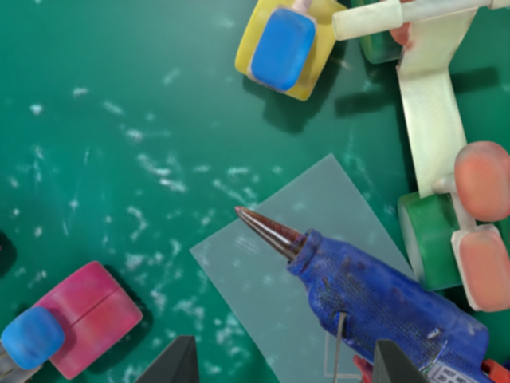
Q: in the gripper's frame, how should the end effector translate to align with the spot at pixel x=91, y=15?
Just 2.8 inches left and 1.1 inches up.
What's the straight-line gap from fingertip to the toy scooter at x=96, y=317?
Approximately 4.0 inches.
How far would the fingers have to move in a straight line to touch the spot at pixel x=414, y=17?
approx 3.6 inches
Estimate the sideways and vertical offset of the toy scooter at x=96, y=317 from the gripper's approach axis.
Move the gripper 2.4 inches left and 2.0 inches down.
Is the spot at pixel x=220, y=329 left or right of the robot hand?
My answer: left.
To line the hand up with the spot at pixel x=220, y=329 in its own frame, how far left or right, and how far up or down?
Aligning the claw with the spot at pixel x=220, y=329 in the gripper's frame takes 0.9 inches left and 2.9 inches down.
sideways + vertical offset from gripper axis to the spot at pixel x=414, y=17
The alignment correction needed for the spot at pixel x=414, y=17 in the gripper frame is 1.2 inches right and 1.7 inches up.
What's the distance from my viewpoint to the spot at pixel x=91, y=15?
Its depth is about 8.6 inches.
